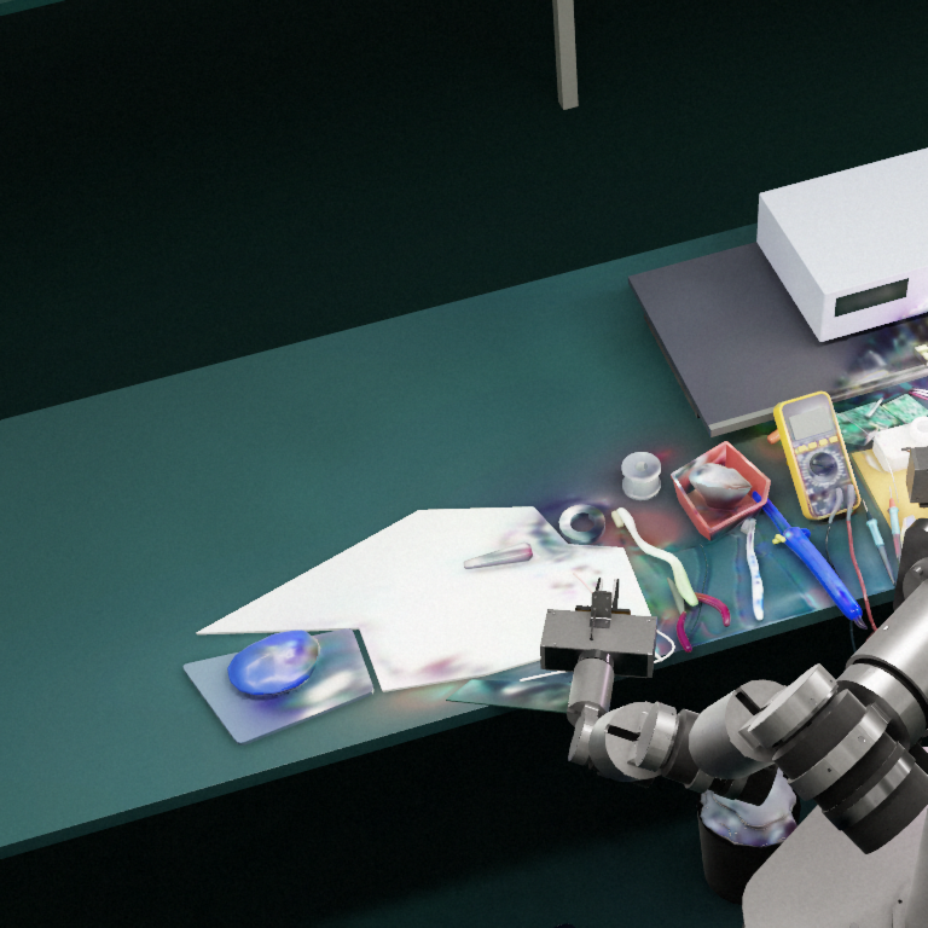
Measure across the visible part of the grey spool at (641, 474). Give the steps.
True size ≈ 7.4 cm
Opposite edges: (641, 451), (641, 499)
Size in the image = 499 − 451 = 48 px
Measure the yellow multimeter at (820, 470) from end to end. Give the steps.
True size ≈ 18.4 cm
Opposite edges: (798, 397), (834, 515)
Size in the image = √((834 − 798)² + (515 − 397)²) = 123 px
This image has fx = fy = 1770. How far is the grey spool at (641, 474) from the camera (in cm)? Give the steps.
Distance from the camera = focal length × true size ÷ size in the image = 1770 × 7.4 ÷ 48 = 272.9 cm
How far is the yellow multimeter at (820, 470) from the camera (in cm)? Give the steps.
Distance from the camera = focal length × true size ÷ size in the image = 1770 × 18.4 ÷ 123 = 264.8 cm
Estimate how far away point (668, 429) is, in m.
2.817
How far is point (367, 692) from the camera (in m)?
2.527
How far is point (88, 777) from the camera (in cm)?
248.5
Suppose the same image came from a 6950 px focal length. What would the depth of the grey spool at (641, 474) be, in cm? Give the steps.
Distance from the camera = focal length × true size ÷ size in the image = 6950 × 7.4 ÷ 48 = 1071.5 cm
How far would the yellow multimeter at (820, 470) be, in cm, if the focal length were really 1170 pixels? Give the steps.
Distance from the camera = focal length × true size ÷ size in the image = 1170 × 18.4 ÷ 123 = 175.0 cm
